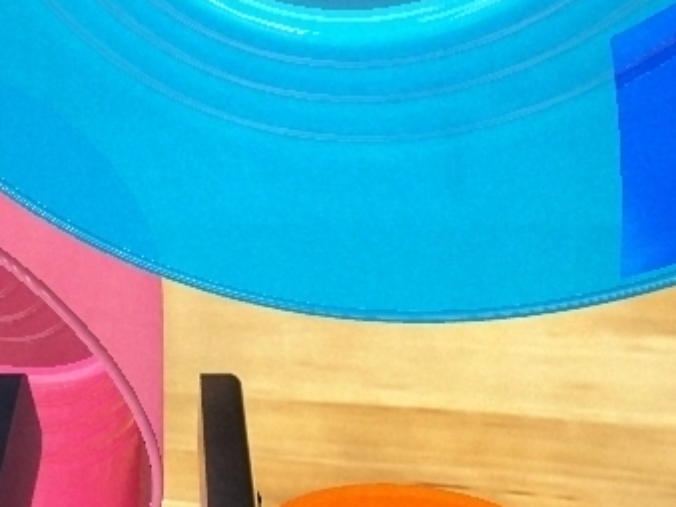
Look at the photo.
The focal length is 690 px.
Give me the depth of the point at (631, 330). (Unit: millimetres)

Approx. 152 millimeters.

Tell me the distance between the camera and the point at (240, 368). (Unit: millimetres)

Approx. 168 millimeters.

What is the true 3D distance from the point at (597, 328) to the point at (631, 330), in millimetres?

Approx. 6 millimeters.

